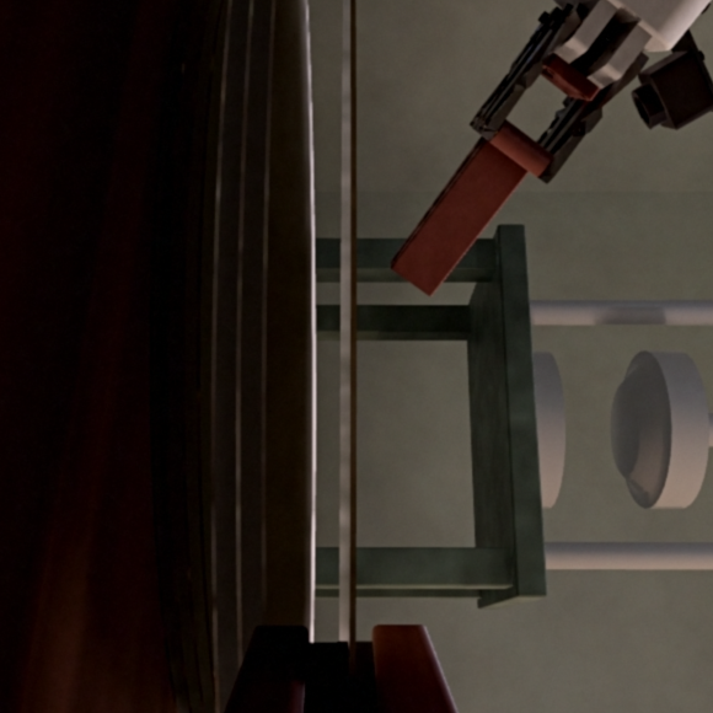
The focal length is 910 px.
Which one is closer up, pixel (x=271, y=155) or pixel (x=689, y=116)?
pixel (x=271, y=155)
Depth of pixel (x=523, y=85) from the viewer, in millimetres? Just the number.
336
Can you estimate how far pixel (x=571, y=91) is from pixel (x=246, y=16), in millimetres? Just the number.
263
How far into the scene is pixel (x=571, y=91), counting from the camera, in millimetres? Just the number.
362
